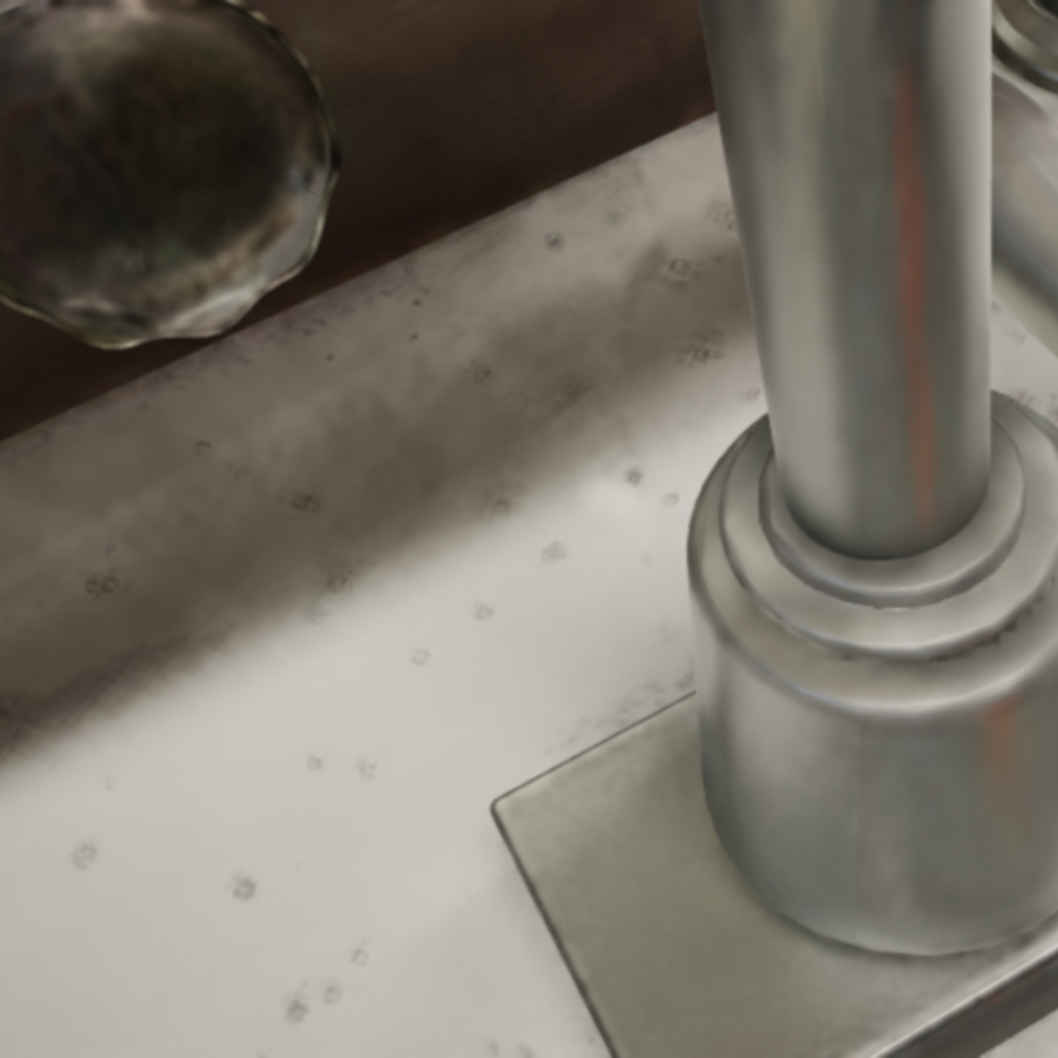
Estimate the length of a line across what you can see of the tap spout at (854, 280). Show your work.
True span ≈ 1.8 cm
Endpoints: (746, 280), (990, 280)
Apparent span = 990 − 746 = 244 px
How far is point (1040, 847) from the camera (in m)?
0.161
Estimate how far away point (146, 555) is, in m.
0.244
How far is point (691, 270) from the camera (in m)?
0.265
